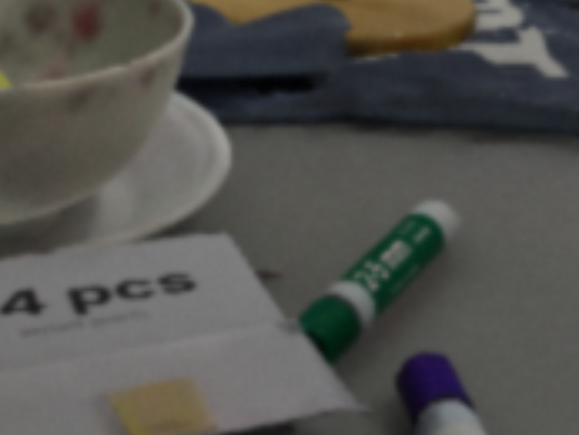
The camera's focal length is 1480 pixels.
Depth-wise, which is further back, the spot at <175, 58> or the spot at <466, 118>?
The spot at <466, 118>.
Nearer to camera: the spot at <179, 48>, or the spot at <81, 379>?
The spot at <81, 379>.
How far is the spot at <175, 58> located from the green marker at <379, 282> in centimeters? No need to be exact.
11 cm.
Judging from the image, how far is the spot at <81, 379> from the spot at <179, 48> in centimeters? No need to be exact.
17 cm.
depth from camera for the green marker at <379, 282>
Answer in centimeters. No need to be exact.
49 cm.
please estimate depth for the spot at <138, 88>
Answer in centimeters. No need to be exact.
50 cm.
